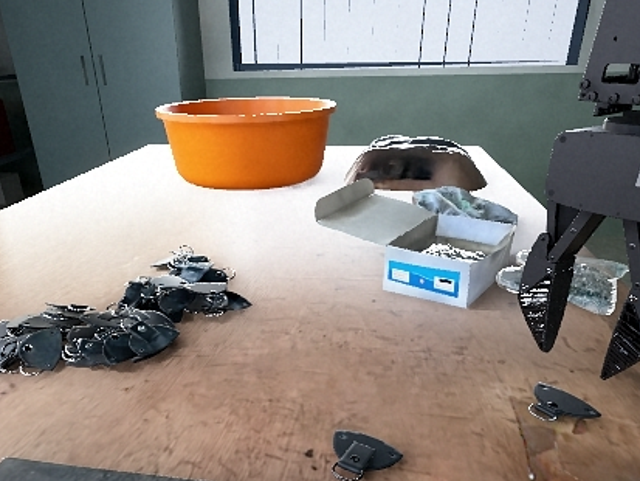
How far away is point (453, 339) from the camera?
50.6cm

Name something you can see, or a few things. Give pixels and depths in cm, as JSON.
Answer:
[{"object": "orange plastic tub", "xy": [293, 140], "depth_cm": 104.8}]

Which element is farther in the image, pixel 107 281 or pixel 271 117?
pixel 271 117

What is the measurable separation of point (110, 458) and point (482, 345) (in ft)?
1.147

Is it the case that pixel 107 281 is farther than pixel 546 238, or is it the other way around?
pixel 107 281

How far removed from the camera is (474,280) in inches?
22.10

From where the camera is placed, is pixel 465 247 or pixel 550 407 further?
pixel 465 247

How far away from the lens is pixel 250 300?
0.585m

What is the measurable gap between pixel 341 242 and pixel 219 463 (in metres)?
0.472

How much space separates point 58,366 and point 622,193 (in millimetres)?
466

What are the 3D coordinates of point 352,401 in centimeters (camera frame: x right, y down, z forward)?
(2.6, 13.3, 40.7)

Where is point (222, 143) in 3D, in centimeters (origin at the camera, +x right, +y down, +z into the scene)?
(-19.2, -18.1, 101.4)

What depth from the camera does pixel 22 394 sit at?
1.333ft

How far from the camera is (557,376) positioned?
447 mm

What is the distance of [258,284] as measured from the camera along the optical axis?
627mm

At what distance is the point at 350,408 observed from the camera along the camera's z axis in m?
0.398

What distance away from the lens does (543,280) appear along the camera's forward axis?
1.298 feet

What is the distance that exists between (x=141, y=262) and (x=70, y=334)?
0.223 metres
